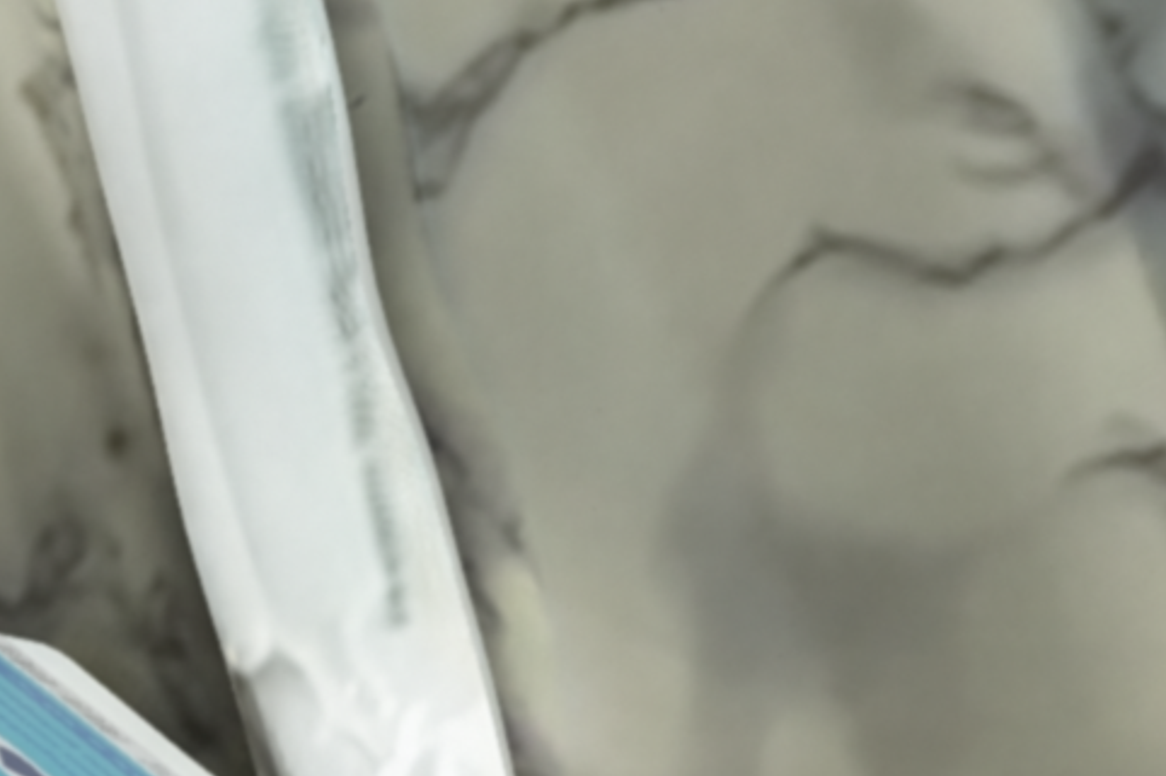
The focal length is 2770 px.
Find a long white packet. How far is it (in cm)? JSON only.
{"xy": [308, 431], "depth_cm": 30.5}
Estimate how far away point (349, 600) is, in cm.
30.3
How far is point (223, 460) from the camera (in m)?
0.305
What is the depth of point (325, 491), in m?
0.304
